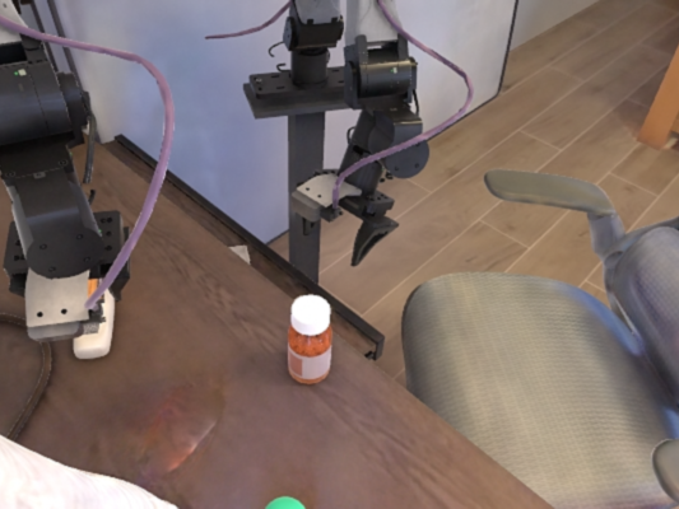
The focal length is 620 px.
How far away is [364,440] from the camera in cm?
63.5

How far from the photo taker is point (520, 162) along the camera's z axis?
232.8cm

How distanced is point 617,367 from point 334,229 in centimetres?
105.9

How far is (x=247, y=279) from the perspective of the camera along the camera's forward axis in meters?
0.792

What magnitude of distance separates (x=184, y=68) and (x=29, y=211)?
1014 mm

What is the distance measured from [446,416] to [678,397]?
438 mm

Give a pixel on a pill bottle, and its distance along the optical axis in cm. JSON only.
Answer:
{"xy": [306, 362], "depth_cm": 65.0}

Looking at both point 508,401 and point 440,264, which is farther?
point 440,264

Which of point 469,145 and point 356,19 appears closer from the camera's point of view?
point 356,19

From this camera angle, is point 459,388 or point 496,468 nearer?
point 496,468

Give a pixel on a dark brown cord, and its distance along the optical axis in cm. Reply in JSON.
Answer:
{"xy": [47, 358], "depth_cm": 68.2}

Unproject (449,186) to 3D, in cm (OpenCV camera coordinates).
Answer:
(39.3, -24.4, 219.3)

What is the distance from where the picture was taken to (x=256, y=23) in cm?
148.1

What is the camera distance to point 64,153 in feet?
1.645

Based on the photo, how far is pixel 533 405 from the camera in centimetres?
101.2

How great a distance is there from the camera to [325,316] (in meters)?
0.620

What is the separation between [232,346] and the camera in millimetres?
714

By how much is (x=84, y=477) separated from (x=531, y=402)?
2.586ft

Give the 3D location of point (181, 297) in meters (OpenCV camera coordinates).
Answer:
(-0.194, 0.053, 0.765)
